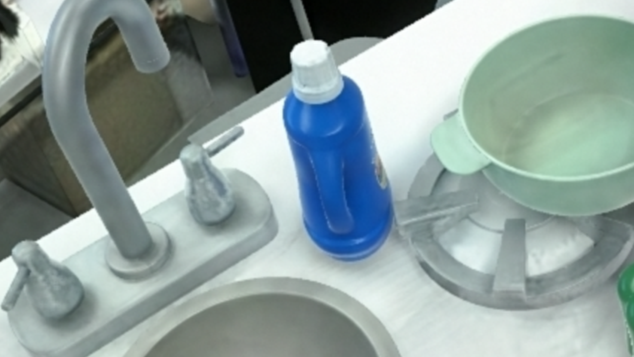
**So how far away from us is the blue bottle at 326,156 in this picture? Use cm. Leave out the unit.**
53.8

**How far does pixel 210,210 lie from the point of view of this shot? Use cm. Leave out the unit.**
60.6

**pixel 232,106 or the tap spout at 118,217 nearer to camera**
tap spout at 118,217

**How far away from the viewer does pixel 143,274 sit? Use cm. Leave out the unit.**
60.3

